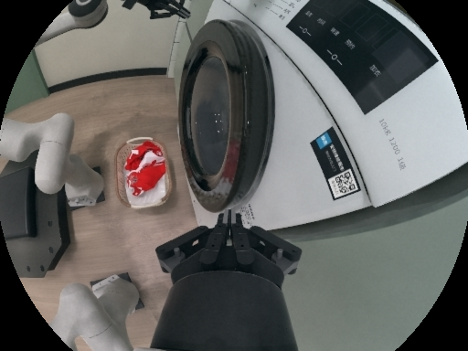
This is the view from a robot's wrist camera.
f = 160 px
Expressed in the hand's own frame, the displacement to the washing machine door at pixel (220, 124) is 21 mm to the left, 122 mm up and 151 mm forward.
Between pixel (273, 15) and pixel (231, 153), the end effector is closest to pixel (231, 153).
Measured from the fingertips, pixel (282, 162) is 97 mm away.
